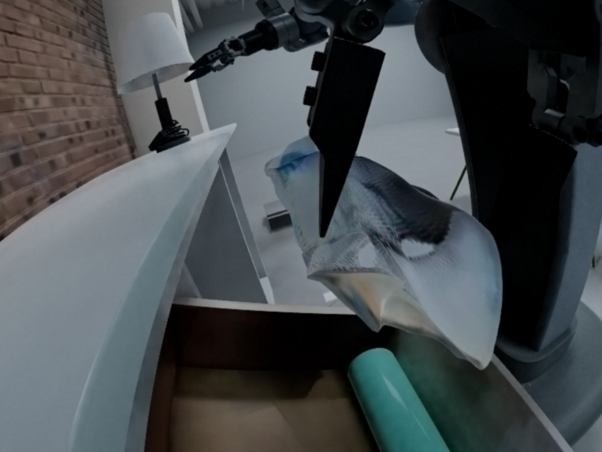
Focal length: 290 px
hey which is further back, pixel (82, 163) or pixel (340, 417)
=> pixel (82, 163)
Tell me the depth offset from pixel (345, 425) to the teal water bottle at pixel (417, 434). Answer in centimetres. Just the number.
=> -6.5
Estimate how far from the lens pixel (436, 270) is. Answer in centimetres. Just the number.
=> 9.3
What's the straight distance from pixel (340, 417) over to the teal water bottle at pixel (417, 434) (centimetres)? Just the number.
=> 10.3
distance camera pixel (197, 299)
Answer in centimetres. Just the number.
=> 29.4
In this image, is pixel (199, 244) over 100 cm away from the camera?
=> no
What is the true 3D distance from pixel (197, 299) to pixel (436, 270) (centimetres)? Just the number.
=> 26.4
